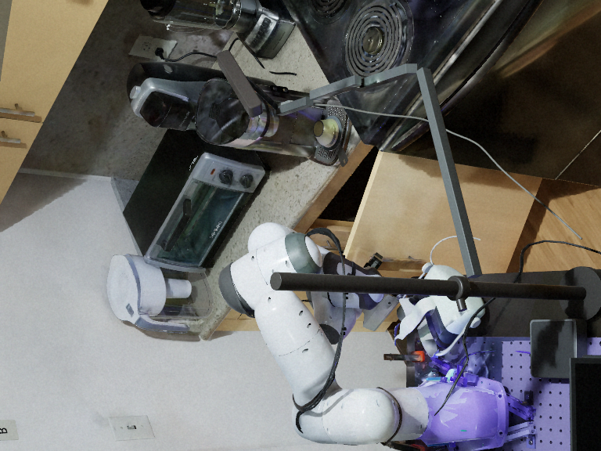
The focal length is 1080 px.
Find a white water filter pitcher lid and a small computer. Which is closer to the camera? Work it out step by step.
White water filter pitcher lid: at (126, 308), depth ~ 289.9 cm
Small computer: at (570, 333), depth ~ 215.7 cm
Depths: 215.7 < 289.9
Closer: small computer
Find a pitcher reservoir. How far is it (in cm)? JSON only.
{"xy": [147, 281], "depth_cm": 289.5}
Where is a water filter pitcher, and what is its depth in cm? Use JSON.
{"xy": [196, 301], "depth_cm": 298.7}
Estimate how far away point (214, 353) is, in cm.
306.7
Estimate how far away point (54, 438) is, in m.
2.584
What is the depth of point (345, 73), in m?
2.577
